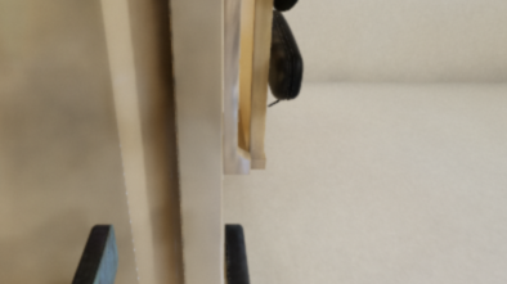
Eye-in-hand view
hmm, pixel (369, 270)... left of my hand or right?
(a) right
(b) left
(a)
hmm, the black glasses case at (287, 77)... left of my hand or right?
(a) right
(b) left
(a)
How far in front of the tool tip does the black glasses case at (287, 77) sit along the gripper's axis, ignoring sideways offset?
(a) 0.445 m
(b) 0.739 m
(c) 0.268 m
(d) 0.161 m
(c)
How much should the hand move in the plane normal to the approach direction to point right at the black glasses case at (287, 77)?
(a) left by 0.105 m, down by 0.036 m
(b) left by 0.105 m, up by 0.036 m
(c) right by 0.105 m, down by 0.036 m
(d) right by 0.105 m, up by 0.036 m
(c)
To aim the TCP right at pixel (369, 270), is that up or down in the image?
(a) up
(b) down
(b)
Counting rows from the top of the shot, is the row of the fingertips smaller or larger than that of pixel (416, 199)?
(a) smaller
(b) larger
(b)
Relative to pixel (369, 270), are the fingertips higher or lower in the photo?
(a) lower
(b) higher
(b)
